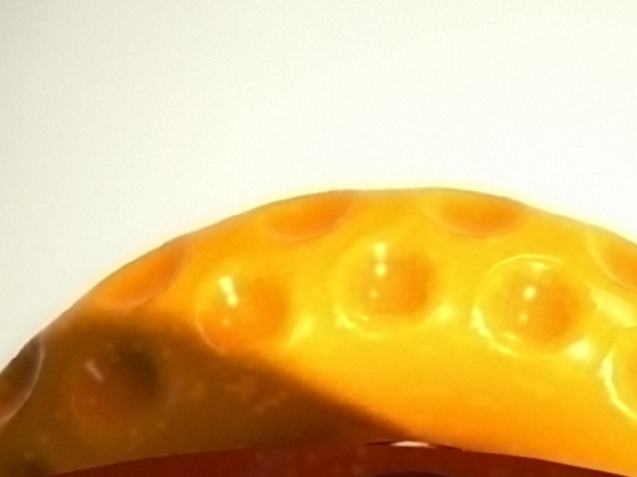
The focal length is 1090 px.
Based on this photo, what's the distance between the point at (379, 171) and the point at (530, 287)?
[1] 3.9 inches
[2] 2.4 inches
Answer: [1]
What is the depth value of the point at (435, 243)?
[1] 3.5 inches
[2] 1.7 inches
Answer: [1]
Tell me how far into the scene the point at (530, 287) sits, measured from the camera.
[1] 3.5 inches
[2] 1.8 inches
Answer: [1]
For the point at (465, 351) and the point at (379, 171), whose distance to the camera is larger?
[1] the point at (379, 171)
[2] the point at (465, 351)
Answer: [1]
